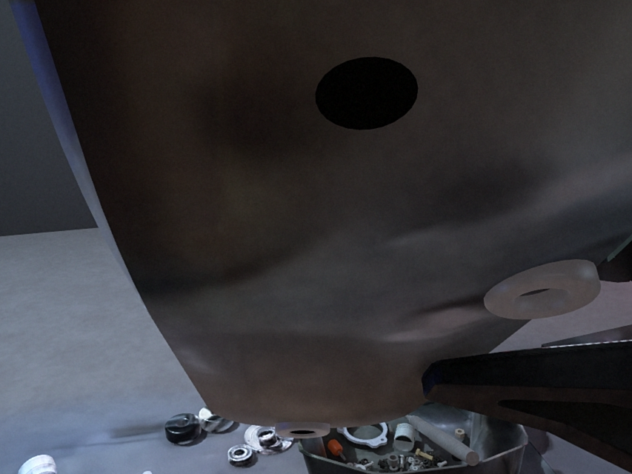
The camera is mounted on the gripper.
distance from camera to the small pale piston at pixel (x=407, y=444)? 127 cm.
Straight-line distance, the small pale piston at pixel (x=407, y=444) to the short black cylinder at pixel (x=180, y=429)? Close to 50 cm.
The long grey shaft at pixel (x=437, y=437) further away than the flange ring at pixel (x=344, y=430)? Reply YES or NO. NO
